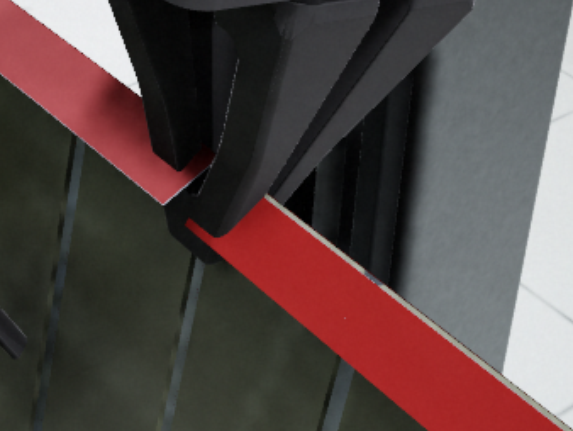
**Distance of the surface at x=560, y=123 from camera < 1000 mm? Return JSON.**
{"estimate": false}

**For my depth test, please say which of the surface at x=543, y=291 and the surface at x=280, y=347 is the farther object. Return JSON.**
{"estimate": "surface at x=543, y=291"}

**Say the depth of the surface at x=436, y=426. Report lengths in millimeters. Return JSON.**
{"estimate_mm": 260}

